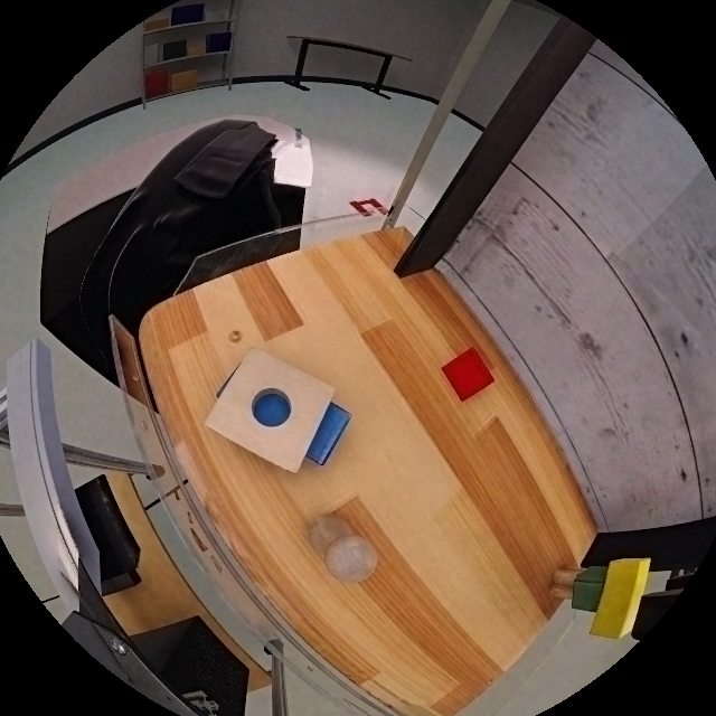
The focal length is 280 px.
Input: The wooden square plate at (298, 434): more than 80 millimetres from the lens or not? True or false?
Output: true
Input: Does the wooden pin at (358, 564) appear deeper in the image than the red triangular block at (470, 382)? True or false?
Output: false
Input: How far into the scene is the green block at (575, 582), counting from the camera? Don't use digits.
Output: one hundred thirteen millimetres
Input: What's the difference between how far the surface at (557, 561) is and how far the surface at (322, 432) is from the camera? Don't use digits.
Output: twenty-two millimetres
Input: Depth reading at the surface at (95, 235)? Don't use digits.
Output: two hundred fourteen millimetres
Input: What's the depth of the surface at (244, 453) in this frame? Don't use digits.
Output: one hundred thirty-six millimetres
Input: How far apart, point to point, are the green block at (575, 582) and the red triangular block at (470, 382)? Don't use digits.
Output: one hundred ninety-four millimetres
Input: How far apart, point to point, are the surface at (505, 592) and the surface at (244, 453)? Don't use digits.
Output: two hundred seven millimetres
